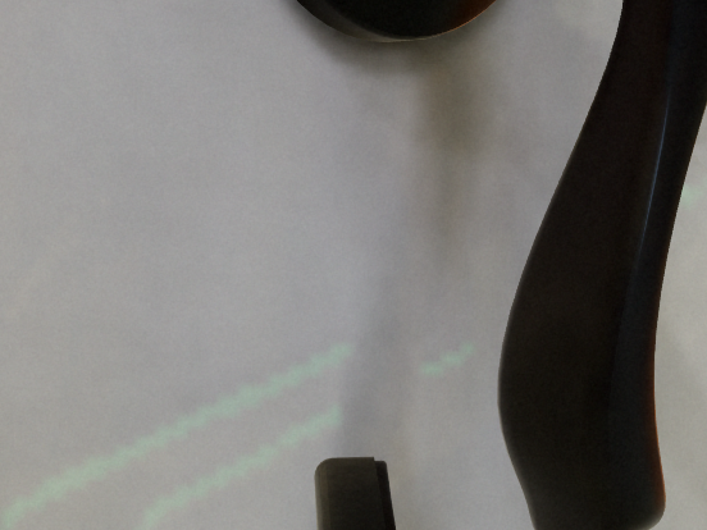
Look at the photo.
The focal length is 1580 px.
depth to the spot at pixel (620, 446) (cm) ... 20
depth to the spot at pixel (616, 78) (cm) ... 20
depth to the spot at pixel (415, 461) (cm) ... 27
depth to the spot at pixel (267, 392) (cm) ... 24
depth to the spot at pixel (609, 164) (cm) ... 20
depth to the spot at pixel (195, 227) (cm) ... 22
